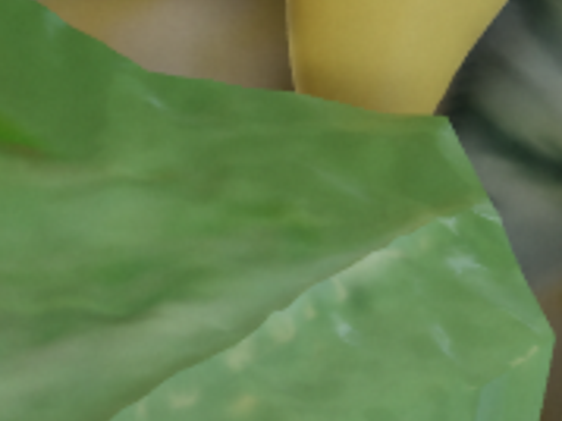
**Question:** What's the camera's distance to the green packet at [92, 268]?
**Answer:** Estimated at 76.8 cm.

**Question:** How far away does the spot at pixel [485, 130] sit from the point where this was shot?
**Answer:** It's roughly 83.3 cm from the lens.

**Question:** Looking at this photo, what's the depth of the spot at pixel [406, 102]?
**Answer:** Roughly 81.9 cm.

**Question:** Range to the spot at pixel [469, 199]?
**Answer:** 78.4 cm or so.

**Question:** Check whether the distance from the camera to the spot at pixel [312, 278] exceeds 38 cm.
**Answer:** Yes.

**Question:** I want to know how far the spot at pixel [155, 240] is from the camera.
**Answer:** Its depth is about 77.4 cm.

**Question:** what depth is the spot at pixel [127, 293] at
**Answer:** It's about 76.3 cm away.

